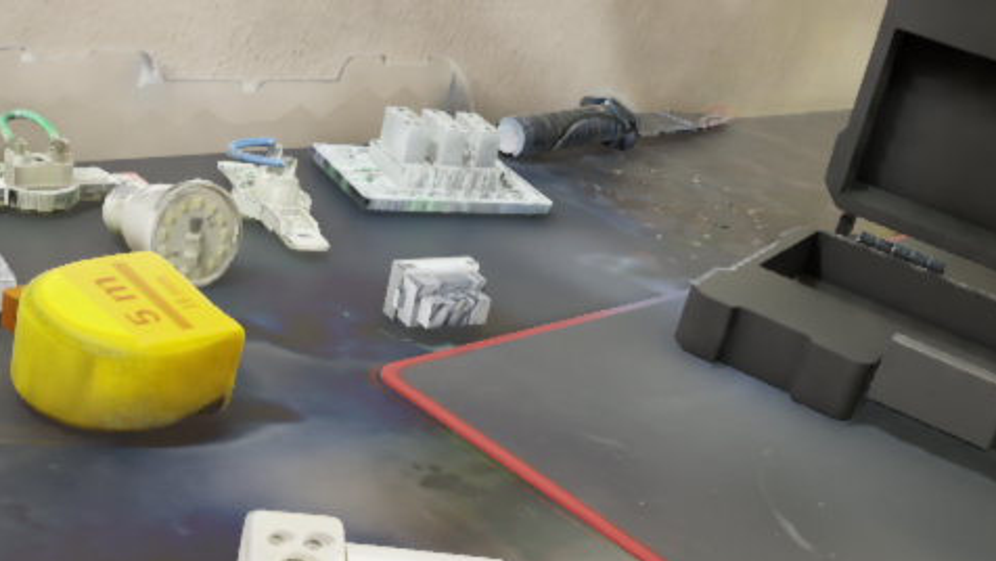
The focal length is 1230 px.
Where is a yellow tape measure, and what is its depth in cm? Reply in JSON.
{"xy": [103, 369], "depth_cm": 38.8}
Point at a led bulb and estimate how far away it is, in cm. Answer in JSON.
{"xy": [201, 235], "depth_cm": 51.2}
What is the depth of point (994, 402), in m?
0.512
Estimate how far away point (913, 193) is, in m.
0.705
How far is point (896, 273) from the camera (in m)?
0.682
